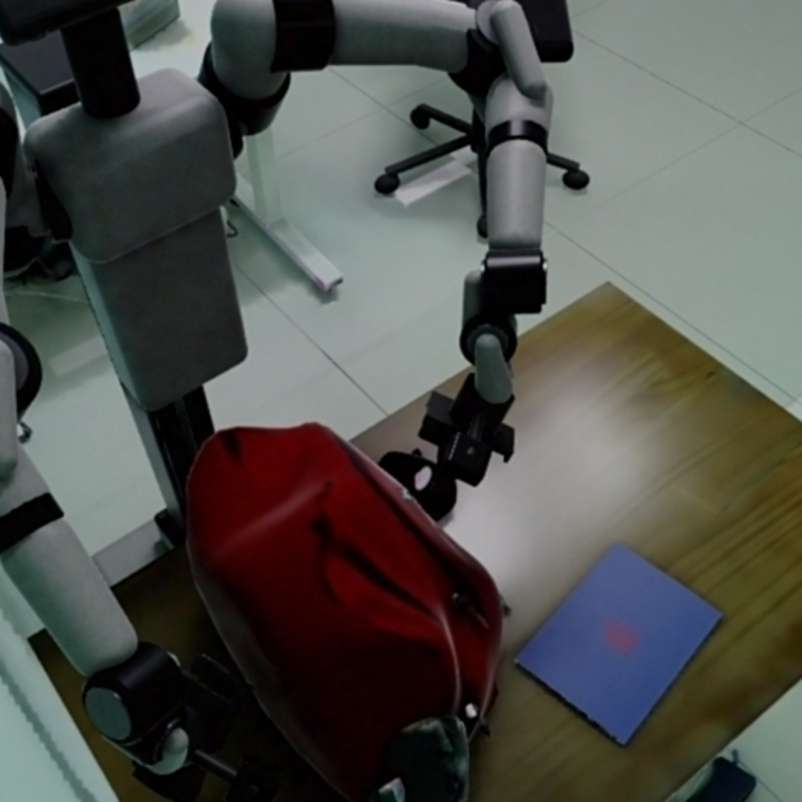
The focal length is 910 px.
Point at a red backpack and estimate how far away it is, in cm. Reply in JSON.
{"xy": [327, 568], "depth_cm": 83.5}
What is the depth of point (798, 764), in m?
1.696
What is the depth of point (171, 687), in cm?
72.3
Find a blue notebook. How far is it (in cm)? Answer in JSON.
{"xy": [583, 662], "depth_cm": 105.1}
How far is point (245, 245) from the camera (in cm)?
263.5
